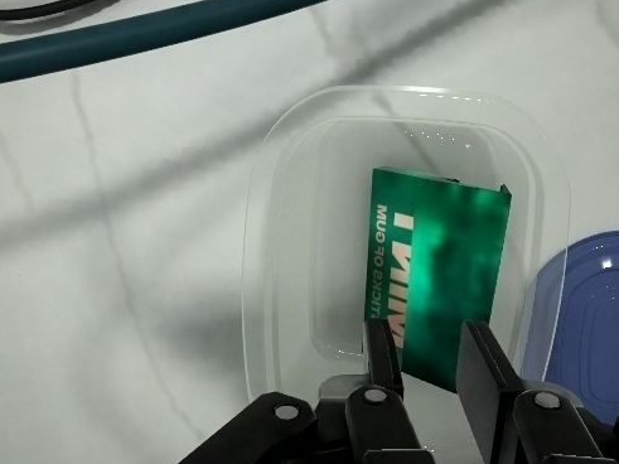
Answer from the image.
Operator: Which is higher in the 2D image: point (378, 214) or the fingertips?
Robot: point (378, 214)
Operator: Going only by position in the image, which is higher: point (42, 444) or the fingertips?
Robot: the fingertips
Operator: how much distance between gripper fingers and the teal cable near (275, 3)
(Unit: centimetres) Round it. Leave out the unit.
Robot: 10
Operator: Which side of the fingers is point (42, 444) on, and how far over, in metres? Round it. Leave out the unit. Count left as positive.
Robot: +0.20
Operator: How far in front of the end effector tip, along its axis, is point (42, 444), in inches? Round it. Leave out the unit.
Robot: 6
